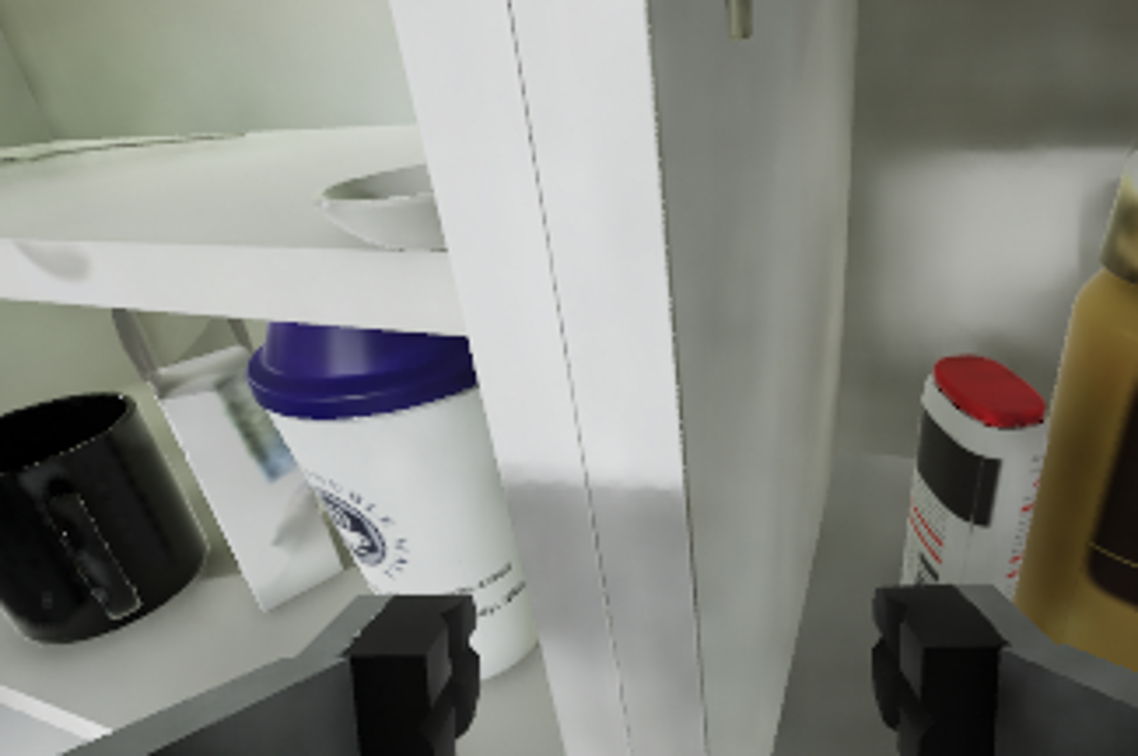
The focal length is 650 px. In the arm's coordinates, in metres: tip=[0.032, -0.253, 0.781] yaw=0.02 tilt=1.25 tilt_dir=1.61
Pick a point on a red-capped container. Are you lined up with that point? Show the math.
Red-capped container: pixel (964, 526)
Going straight down, the gripper lands: below the picture
Gap right in the picture ≈ 0.093 m
Gap up in the picture ≈ 0.107 m
Picture right, in the arm's axes = (cos(yaw), sin(yaw)) = (cos(0.02), sin(0.02)) = (1.000, 0.020)
Picture up, in the arm's axes = (-sin(yaw), cos(yaw)) = (-0.020, 1.000)
Move = gap right × picture right + gap up × picture up = 0.093 × (1.000, 0.020) + 0.107 × (-0.020, 1.000) = (0.091, 0.109) m
Goal = tip + move = (0.032, -0.253) + (0.091, 0.109) = (0.123, -0.144) m
Length of the move = √(0.091² + 0.109²) = 0.142 m
Lined up (within 0.02 m)? 0.142 ≥ 0.02, so no
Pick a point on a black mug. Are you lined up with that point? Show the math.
Black mug: pixel (50, 554)
Going straight down, the gripper lands: below the picture
Gap right in the picture ≈ -0.275 m
Gap up in the picture ≈ 0.150 m
Picture right, in the arm's axes = (cos(yaw), sin(yaw)) = (cos(0.02), sin(0.02)) = (1.000, 0.020)
Picture up, in the arm's axes = (-sin(yaw), cos(yaw)) = (-0.020, 1.000)
Move = gap right × picture right + gap up × picture up = -0.275 × (1.000, 0.020) + 0.150 × (-0.020, 1.000) = (-0.278, 0.144) m
Goal = tip + move = (0.032, -0.253) + (-0.278, 0.144) = (-0.246, -0.109) m
Length of the move = √((-0.278)² + 0.144²) = 0.313 m
Lined up (within 0.02 m)? 0.313 ≥ 0.02, so no
